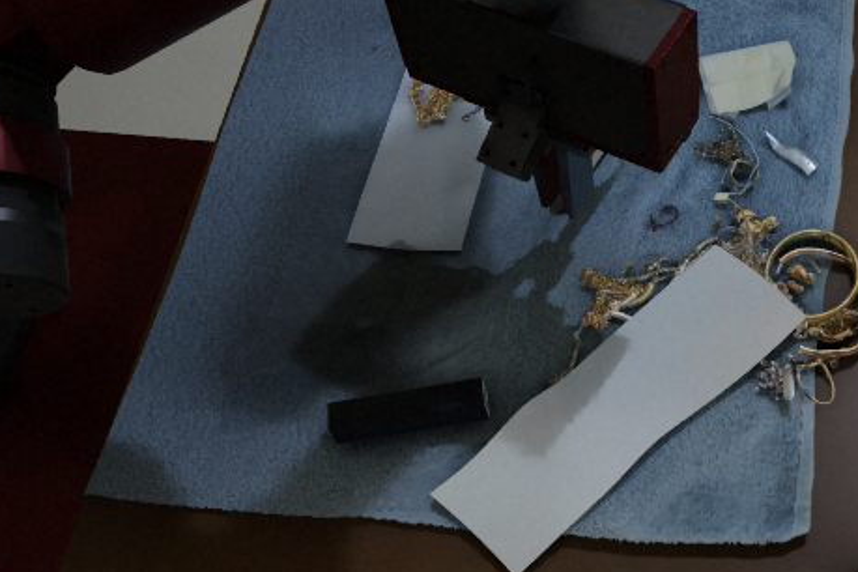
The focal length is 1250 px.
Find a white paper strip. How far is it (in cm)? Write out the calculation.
Location: (589, 402)
Edge pixels: (474, 532), (762, 276)
Size in pixels = √((762 − 474)² + (532 − 276)²) = 385 px
Real size ≈ 22.7 cm
Distance from the camera = focal length × real size ÷ size in pixels = 1250 × 22.7 ÷ 385 = 73.7 cm
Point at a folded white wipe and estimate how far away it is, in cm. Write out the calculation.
Location: (748, 70)
Edge pixels: (702, 89), (792, 72)
Size in pixels = √((792 − 702)² + (89 − 72)²) = 92 px
Real size ≈ 5.8 cm
Distance from the camera = focal length × real size ÷ size in pixels = 1250 × 5.8 ÷ 92 = 78.8 cm
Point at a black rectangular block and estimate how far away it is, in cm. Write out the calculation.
Location: (382, 414)
Edge pixels: (327, 424), (487, 397)
Size in pixels = √((487 − 327)² + (424 − 397)²) = 162 px
Real size ≈ 9.3 cm
Distance from the camera = focal length × real size ÷ size in pixels = 1250 × 9.3 ÷ 162 = 71.8 cm
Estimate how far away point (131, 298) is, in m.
1.318
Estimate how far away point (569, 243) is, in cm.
77.8
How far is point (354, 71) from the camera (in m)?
0.857
